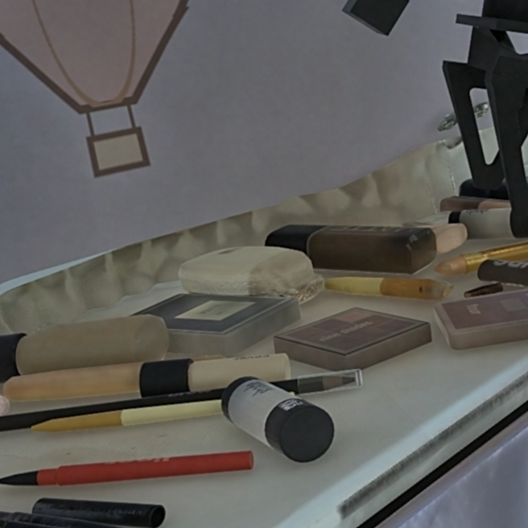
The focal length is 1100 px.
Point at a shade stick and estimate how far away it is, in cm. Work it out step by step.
Pixel: (243, 399)
Edges: (242, 428), (269, 384)
Size in pixels = √((269 − 242)² + (428 − 384)²) = 52 px
Physical size ≈ 2.2 cm
Depth = focal length × physical size / size in pixels = 1100 × 2.2 / 52 = 46.5 cm
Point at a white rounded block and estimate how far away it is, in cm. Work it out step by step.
Pixel: (282, 263)
Edges: (181, 265), (323, 278)
Size in pixels = √((323 − 181)² + (278 − 265)²) = 143 px
Physical size ≈ 9.4 cm
Depth = focal length × physical size / size in pixels = 1100 × 9.4 / 143 = 72.3 cm
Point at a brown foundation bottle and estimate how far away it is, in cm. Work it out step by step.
Pixel: (380, 253)
Edges: (306, 248), (436, 251)
Size in pixels = √((436 − 306)² + (251 − 248)²) = 130 px
Physical size ≈ 9.1 cm
Depth = focal length × physical size / size in pixels = 1100 × 9.1 / 130 = 77.0 cm
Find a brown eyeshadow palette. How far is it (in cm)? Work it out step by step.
Pixel: (348, 338)
Edges: (295, 361), (413, 318)
Size in pixels = √((413 − 295)² + (361 − 318)²) = 126 px
Physical size ≈ 6.6 cm
Depth = focal length × physical size / size in pixels = 1100 × 6.6 / 126 = 57.6 cm
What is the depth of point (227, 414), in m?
0.491
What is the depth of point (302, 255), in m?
0.695
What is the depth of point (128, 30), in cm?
77.7
